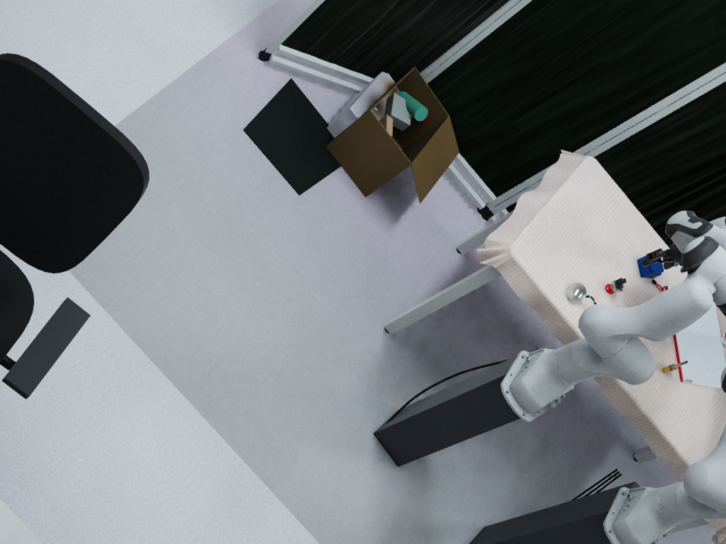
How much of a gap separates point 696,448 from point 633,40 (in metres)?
1.301

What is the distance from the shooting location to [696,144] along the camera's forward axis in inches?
162.65

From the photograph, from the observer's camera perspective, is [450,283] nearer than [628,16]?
No

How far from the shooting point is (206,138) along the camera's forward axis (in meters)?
4.296

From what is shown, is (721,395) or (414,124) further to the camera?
(414,124)

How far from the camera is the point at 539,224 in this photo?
3.930 m

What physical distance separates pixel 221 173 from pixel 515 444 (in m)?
1.422

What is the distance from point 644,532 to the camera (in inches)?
142.23

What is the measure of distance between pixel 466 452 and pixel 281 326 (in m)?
0.805

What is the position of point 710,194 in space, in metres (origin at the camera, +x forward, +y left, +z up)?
(4.200, -1.145, 0.256)

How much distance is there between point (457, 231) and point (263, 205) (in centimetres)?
82.1

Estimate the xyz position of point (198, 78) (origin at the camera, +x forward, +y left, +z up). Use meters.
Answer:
(4.363, 0.564, 0.663)

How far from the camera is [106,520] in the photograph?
11.986ft

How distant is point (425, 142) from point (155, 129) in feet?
3.075

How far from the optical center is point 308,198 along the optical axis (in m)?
4.441

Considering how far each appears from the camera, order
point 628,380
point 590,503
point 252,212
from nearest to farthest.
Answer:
1. point 628,380
2. point 590,503
3. point 252,212

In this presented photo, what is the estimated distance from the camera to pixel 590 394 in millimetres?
4842

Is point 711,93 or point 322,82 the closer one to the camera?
point 711,93

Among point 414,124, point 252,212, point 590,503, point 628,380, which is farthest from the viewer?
point 414,124

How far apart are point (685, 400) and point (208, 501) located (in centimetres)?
151.6

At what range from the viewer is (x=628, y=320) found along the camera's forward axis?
3.361 m

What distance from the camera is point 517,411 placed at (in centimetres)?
361.1

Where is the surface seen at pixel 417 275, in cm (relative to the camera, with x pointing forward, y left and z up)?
(458.4, -19.5, -1.4)
